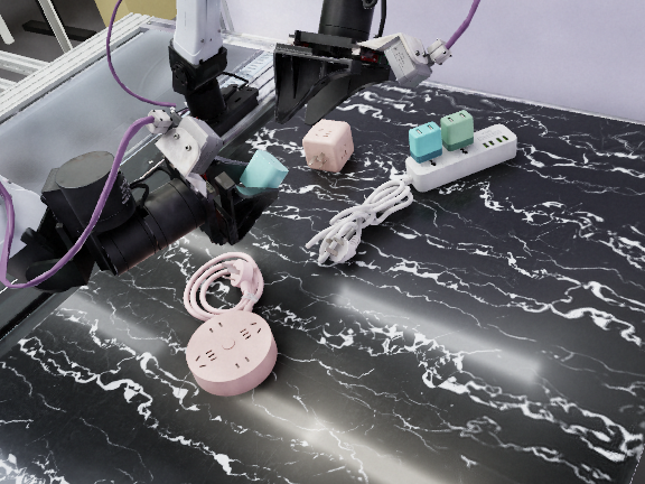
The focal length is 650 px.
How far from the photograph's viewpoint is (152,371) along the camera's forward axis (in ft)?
2.513

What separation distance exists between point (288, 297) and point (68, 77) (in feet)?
2.981

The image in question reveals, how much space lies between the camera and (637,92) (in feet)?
3.260

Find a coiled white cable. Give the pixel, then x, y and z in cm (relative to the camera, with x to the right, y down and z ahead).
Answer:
(346, 247), at (3.0, 0.6, 81.5)

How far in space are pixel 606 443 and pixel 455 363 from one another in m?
0.164

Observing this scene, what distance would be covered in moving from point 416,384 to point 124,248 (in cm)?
33.3

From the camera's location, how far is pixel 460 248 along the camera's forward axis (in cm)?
82.2

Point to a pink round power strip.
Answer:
[224,352]

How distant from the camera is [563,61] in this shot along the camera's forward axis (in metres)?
1.031

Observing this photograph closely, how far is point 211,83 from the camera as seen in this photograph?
1.078 metres

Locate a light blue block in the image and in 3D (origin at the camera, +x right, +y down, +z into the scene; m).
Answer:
(430, 140), at (0.149, -0.140, 0.890)

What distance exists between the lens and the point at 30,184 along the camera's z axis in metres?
1.107

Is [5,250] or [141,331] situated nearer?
[5,250]

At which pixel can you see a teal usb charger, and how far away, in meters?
(262, 176), 0.739 meters

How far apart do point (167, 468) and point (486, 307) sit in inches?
15.47

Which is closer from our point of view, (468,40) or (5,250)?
(5,250)

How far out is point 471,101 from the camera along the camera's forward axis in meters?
1.059

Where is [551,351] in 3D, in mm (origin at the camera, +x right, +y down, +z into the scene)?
(244, 117, 689)

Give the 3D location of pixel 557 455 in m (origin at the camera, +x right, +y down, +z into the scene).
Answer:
(0.220, 0.200, 0.606)

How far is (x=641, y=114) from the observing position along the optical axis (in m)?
1.014

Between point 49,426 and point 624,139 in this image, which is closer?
point 49,426

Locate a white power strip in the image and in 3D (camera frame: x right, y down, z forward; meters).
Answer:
[433,174], at (0.155, -0.094, 0.899)

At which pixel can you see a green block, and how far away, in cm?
(458, 126), 89.2 cm
